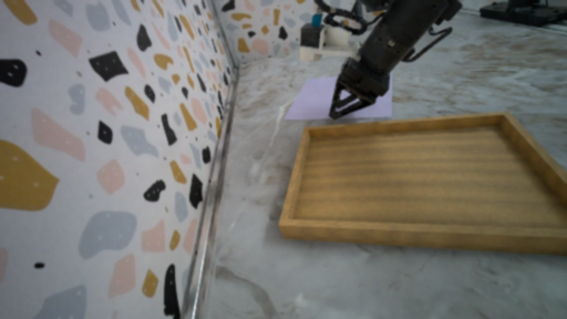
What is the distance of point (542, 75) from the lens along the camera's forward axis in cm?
40.7

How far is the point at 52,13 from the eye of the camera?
0.198 metres

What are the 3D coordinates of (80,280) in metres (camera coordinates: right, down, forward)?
(-0.135, 0.080, 0.163)

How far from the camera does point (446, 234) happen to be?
0.214 metres

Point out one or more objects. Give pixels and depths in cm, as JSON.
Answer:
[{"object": "wooden tray", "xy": [329, 229], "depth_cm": 24.5}]

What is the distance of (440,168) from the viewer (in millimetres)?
291

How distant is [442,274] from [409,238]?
0.119 ft

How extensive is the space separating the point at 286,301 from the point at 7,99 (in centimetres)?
24.7

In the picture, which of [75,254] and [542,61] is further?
[542,61]

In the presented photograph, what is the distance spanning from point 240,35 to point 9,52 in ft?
2.646

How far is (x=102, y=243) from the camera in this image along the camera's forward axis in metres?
0.188

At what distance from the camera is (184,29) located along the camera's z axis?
51.1 centimetres

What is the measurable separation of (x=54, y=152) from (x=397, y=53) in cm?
36.7

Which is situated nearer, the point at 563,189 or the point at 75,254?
the point at 75,254

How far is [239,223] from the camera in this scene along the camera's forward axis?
1.002 ft

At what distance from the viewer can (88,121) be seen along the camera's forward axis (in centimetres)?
20.5

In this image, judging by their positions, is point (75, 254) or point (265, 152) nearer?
point (75, 254)

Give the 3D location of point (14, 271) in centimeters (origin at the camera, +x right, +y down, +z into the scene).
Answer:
(-14.2, 5.9, 13.0)
